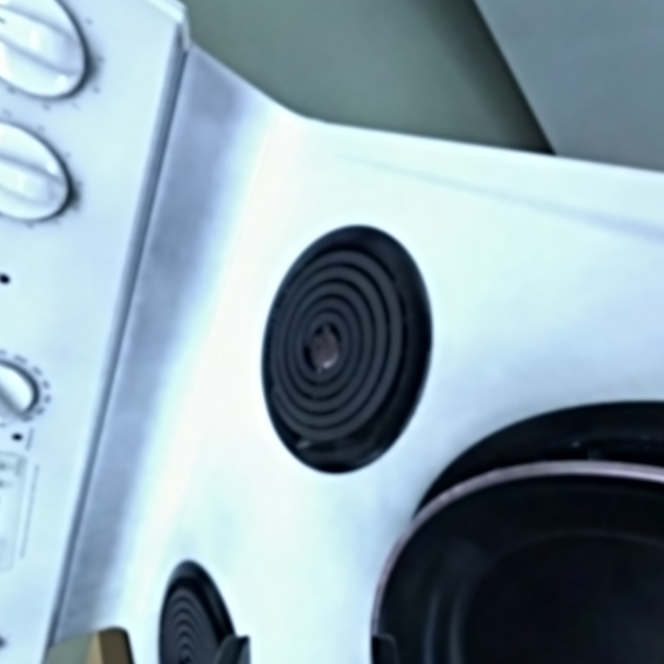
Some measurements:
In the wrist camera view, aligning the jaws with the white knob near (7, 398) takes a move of 255 millimeters to the left and 37 millimeters up.
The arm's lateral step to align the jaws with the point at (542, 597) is 93 millimeters to the right.
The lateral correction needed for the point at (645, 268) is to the right.
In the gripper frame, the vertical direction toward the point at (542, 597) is down.
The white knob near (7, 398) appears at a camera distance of 270 millimeters.
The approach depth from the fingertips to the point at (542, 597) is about 49 millimeters.
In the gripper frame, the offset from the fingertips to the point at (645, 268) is 131 millimeters to the right, 116 millimeters up and 65 millimeters forward.
